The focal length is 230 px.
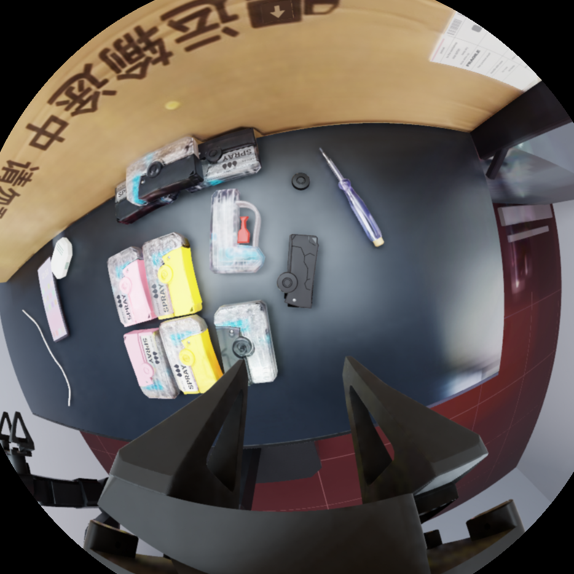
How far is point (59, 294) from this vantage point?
255 mm

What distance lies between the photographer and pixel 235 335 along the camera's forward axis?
0.227 meters

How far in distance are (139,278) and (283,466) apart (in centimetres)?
102.3

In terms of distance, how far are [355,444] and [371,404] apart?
0.107ft

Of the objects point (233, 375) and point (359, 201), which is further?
point (359, 201)

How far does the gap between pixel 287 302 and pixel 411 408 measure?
0.571 ft

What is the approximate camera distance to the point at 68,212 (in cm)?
20.8

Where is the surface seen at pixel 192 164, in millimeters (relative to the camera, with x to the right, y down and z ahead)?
(-95, -123, 191)

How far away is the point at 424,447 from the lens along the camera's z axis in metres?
0.037

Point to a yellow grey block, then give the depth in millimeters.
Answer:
(175, 300), 226 millimeters

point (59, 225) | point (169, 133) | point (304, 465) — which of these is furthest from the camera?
point (304, 465)

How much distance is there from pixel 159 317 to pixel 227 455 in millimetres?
198

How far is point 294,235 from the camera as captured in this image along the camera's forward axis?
0.218 m

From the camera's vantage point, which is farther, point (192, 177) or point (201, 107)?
point (192, 177)

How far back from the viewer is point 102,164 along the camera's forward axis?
163mm

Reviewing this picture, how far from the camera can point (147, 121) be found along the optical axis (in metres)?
0.143

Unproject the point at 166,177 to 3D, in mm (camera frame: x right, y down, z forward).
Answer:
(-124, -113, 192)

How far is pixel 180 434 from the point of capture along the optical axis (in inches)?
1.83
